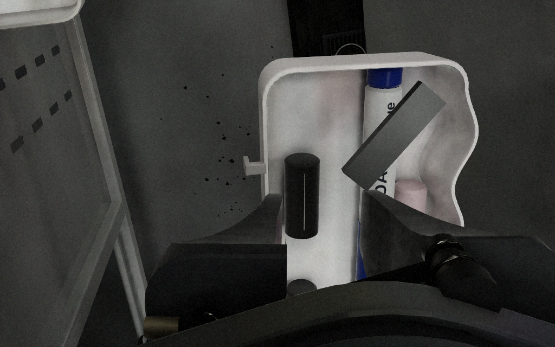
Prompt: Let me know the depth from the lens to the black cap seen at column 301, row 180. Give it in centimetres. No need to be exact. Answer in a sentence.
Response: In camera coordinates, the black cap seen at column 301, row 180 has a depth of 22 cm.

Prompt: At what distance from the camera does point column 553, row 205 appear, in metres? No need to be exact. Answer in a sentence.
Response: The estimated depth of point column 553, row 205 from the camera is 0.45 m.

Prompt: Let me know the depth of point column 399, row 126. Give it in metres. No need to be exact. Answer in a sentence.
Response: Relative to the camera, point column 399, row 126 sits at a depth of 0.13 m.

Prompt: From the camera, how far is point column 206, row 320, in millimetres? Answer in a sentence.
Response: The distance between the lens and point column 206, row 320 is 83 mm.

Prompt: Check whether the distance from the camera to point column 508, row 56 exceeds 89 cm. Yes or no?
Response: No

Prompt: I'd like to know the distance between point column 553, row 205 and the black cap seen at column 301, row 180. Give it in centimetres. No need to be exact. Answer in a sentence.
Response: Measured in 3D, the distance from point column 553, row 205 to the black cap seen at column 301, row 180 is 32 cm.

